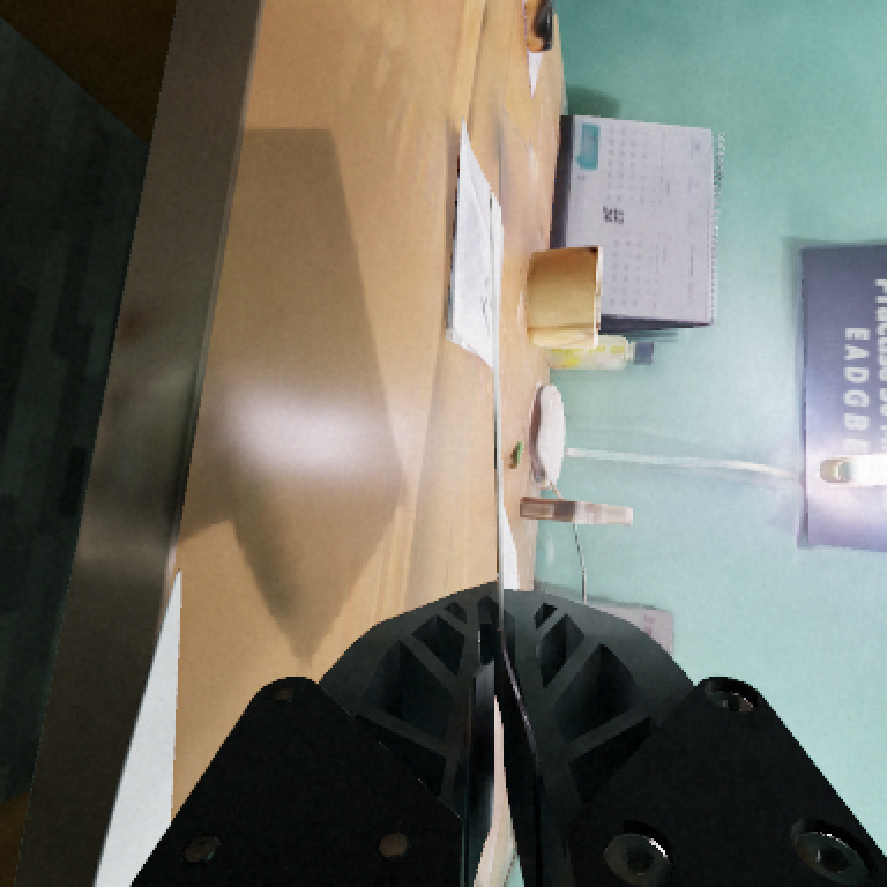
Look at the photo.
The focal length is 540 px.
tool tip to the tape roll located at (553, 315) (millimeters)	418
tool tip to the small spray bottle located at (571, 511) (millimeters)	411
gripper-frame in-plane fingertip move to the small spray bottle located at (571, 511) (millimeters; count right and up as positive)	[80, -109]
